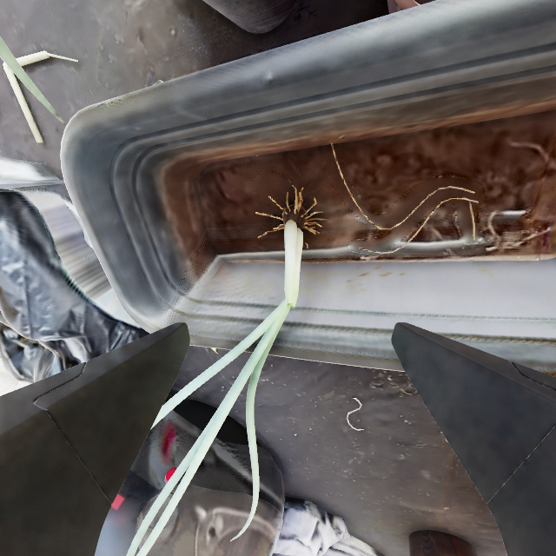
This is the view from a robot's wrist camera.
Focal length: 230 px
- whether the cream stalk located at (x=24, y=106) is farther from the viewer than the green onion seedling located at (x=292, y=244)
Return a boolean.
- true
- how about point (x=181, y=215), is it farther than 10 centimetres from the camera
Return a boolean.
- true
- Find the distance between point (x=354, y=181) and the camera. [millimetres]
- Depth: 167 millimetres.
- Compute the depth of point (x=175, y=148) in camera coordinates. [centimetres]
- About 14.1 centimetres.
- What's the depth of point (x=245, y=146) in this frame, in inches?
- It's 5.9 inches away.
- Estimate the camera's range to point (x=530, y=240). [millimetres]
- About 155 millimetres from the camera.
